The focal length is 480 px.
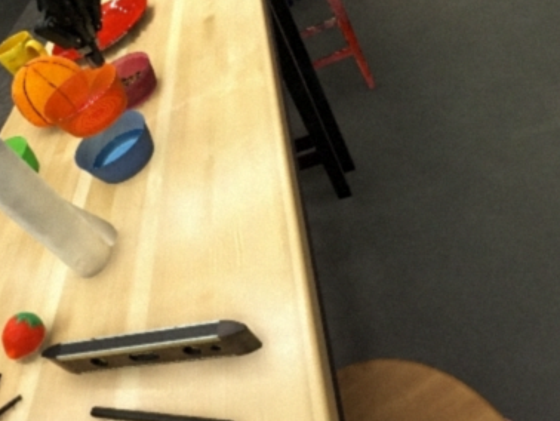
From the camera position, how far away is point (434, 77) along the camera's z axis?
1.962 meters

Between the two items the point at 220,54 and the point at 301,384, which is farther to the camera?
the point at 220,54

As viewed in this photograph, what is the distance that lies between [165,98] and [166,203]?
0.247m

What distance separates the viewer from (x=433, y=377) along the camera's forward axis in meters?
0.708

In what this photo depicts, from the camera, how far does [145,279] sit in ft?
1.840

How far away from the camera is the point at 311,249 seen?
633 millimetres

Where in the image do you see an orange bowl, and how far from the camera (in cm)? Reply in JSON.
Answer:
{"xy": [104, 88], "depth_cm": 69.3}

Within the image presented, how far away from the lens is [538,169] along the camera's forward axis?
5.171ft

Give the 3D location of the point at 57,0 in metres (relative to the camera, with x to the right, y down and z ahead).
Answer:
(-0.299, -0.280, 0.584)

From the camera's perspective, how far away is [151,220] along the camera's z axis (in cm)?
61.7

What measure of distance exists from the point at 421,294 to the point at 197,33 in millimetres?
1004

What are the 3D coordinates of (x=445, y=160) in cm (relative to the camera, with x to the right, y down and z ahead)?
(57.2, -18.6, 171.5)

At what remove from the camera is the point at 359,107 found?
2014 mm

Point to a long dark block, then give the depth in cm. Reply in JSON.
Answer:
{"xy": [159, 341], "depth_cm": 45.3}

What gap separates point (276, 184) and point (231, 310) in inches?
6.23

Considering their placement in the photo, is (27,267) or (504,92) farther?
(504,92)

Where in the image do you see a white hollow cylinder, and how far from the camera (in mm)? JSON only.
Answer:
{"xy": [92, 233], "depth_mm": 577}

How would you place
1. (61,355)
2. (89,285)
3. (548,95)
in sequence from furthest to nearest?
(548,95), (89,285), (61,355)

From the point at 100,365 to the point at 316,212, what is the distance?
4.352 feet

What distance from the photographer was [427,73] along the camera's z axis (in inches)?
78.40
